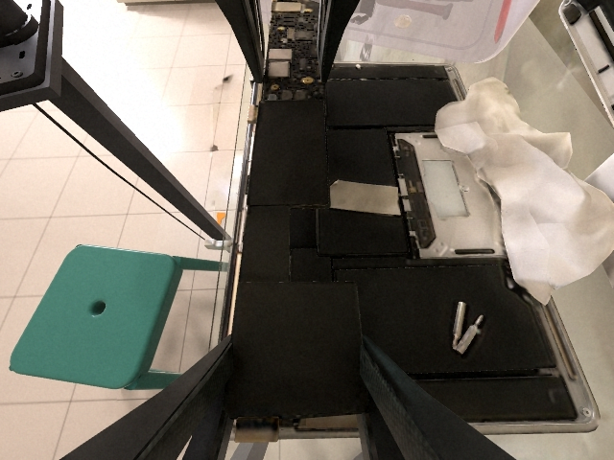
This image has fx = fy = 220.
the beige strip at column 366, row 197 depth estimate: 6.5 in.
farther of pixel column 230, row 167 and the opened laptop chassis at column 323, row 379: Pixel column 230, row 167.
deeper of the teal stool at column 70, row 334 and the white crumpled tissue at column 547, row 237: The teal stool.
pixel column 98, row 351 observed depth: 19.8 in.
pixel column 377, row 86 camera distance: 8.5 in.
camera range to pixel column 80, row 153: 51.8 in.
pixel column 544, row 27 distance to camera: 10.7 in.
